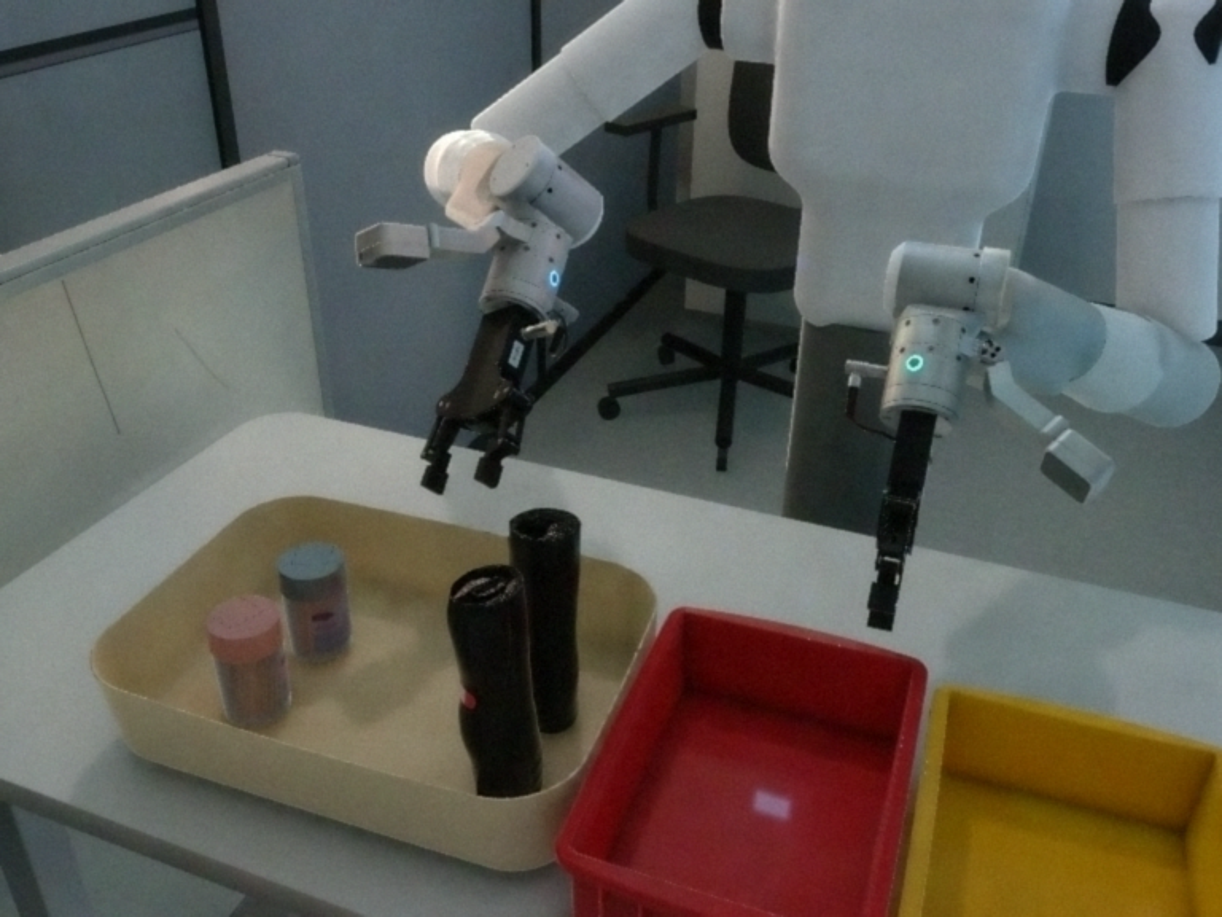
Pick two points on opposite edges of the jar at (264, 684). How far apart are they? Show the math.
Physical span ~ 4.6 cm
Endpoints: (221, 694), (289, 679)
Span in pixels = sqrt((289 - 221)**2 + (694 - 679)**2) = 70 px
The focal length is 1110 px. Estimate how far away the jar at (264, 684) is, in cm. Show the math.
Depth = focal length * physical span / span in pixels = 1110 * 4.6 / 70 = 72.9 cm
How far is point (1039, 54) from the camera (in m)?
0.98
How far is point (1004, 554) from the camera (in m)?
2.30
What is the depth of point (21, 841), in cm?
88.9
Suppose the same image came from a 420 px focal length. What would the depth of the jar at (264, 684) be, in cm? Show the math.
Depth = focal length * physical span / span in pixels = 420 * 4.6 / 70 = 27.6 cm
